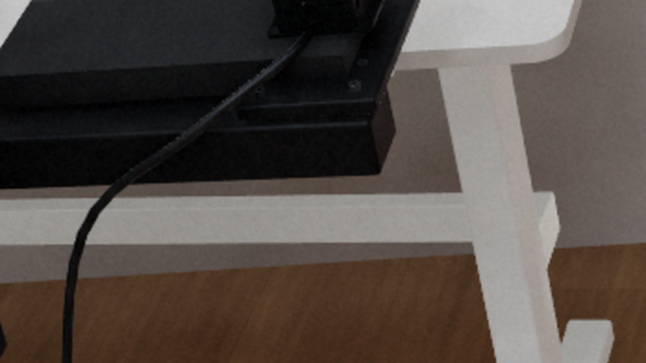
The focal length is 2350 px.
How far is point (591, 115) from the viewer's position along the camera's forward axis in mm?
2720

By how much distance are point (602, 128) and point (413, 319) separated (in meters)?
0.345

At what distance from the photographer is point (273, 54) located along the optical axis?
1.695 meters

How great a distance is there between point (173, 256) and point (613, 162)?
573mm

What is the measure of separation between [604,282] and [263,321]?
42.5cm

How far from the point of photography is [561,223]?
110.67 inches

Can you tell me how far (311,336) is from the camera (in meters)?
2.884

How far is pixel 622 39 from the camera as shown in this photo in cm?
265.7

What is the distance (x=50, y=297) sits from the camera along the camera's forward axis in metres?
3.074

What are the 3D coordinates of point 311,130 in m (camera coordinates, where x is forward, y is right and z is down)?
(1.664, -0.008, -0.036)

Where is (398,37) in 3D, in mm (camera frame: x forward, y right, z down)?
(1722, 56, -105)

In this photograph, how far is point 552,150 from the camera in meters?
2.756

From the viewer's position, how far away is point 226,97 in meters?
1.721

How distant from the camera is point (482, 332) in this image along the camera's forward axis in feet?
9.256

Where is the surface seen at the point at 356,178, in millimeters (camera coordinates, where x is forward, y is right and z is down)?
(2827, 40, -3)
